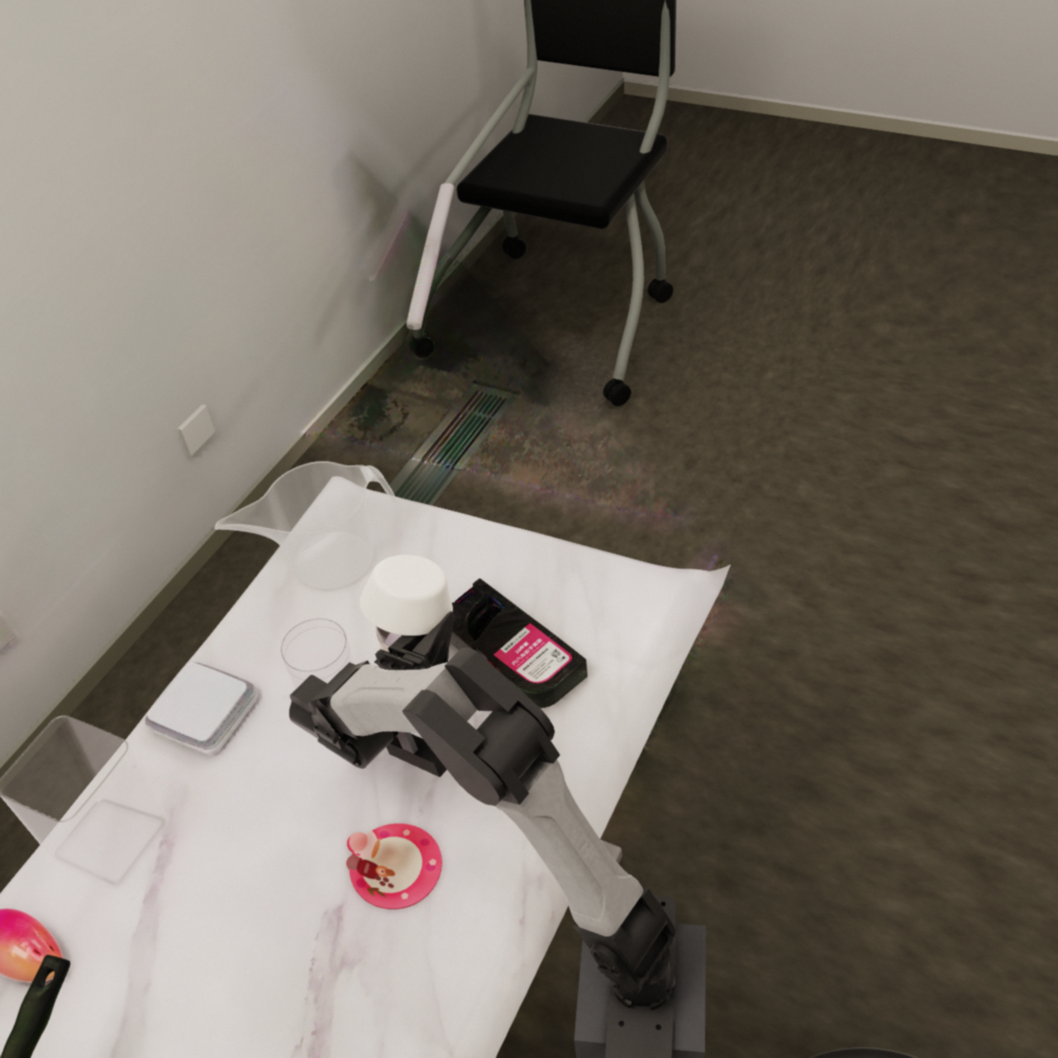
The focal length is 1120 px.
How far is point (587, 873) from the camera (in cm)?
111.2
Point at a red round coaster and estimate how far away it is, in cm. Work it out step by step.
Pixel: (400, 882)
Edge pixels: (350, 877), (441, 854)
Span in the image = sqrt((441 - 350)**2 + (877 - 854)**2) = 94 px
Real span ~ 11.2 cm
Distance from the camera = focal length * real span / span in the image = 1120 * 11.2 / 94 = 133.4 cm
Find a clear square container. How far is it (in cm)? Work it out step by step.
Pixel: (79, 764)
Edge pixels: (28, 746), (147, 851)
Span in the image = sqrt((147 - 28)**2 + (851 - 746)**2) = 159 px
Real span ~ 19.8 cm
Distance from the camera = focal length * real span / span in the image = 1120 * 19.8 / 159 = 139.5 cm
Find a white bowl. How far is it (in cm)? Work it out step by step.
Pixel: (394, 603)
Edge pixels: (368, 578), (447, 612)
Span in the image = sqrt((447 - 368)**2 + (612 - 578)**2) = 86 px
Real span ~ 10.5 cm
Distance from the camera = focal length * real span / span in the image = 1120 * 10.5 / 86 = 136.7 cm
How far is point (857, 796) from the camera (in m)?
2.176
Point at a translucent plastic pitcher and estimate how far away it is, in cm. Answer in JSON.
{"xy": [326, 526], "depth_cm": 176.4}
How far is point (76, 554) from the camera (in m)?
2.354
